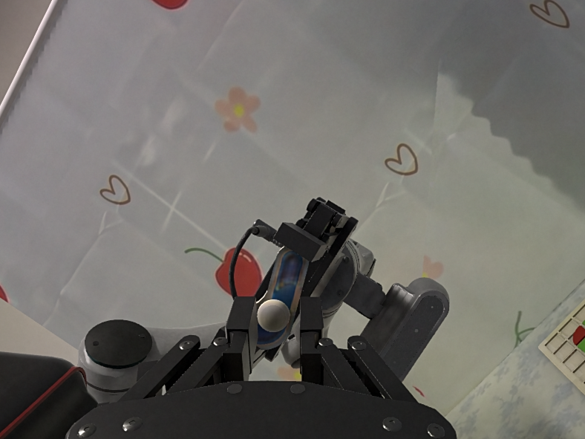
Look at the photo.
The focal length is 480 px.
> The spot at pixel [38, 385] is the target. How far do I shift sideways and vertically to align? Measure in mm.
161 mm to the left; 109 mm down
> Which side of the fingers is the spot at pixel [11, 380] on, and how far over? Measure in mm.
176 mm to the left
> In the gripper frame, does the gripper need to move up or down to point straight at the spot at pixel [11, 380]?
down
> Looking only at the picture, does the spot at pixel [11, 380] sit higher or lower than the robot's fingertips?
lower
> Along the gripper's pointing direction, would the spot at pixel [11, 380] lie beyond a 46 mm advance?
yep
